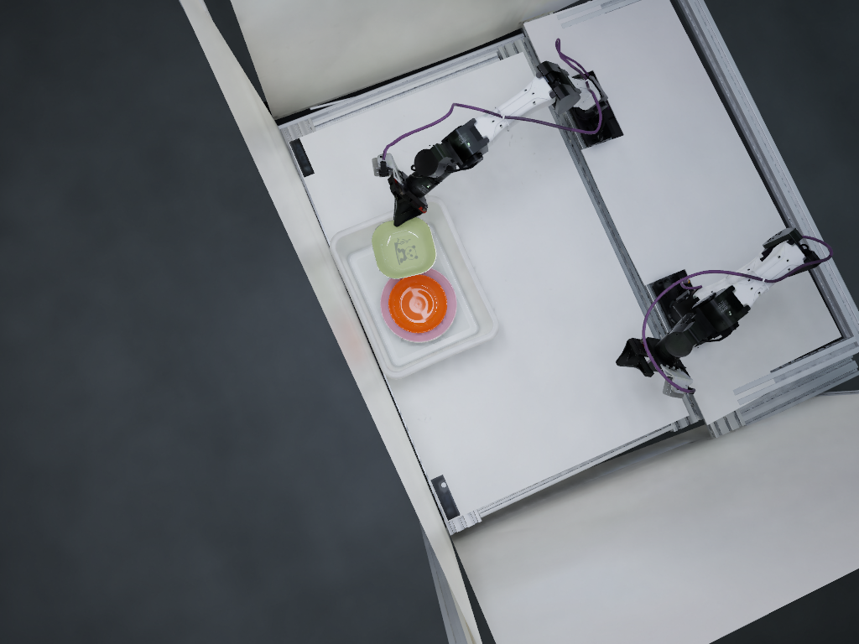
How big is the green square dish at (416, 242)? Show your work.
Physical size ~ 14.4 cm
Edge pixels: (374, 254), (433, 240)
Size in the image = sqrt((433 - 374)**2 + (254 - 240)**2) = 61 px
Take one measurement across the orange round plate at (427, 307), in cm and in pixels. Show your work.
Physical size ~ 15.2 cm
Edge pixels: (388, 303), (447, 303)
Size in the image = 447 - 388 = 59 px
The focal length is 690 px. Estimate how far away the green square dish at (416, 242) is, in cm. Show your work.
Distance from the camera = focal length * physical size / size in the image = 690 * 14.4 / 61 = 162.9 cm
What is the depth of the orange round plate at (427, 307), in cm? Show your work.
Distance from the camera = focal length * physical size / size in the image = 690 * 15.2 / 59 = 177.8 cm
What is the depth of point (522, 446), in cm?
178.4
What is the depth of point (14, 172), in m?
2.58
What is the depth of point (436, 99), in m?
1.90
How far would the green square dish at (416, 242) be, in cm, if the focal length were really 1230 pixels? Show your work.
Distance from the camera = focal length * physical size / size in the image = 1230 * 14.4 / 61 = 290.4 cm
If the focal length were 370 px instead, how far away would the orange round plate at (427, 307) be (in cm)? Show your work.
Distance from the camera = focal length * physical size / size in the image = 370 * 15.2 / 59 = 95.3 cm
